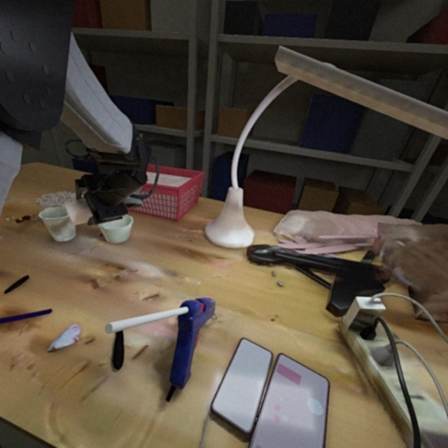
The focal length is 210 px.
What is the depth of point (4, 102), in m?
0.109
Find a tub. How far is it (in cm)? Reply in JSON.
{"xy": [65, 226], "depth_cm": 52.2}
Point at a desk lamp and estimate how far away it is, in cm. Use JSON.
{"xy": [242, 234], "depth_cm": 59.8}
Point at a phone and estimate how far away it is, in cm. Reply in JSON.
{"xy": [241, 379], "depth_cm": 29.6}
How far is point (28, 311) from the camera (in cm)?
36.3
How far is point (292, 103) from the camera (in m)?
1.321
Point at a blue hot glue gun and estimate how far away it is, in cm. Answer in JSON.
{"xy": [187, 332], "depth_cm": 28.1}
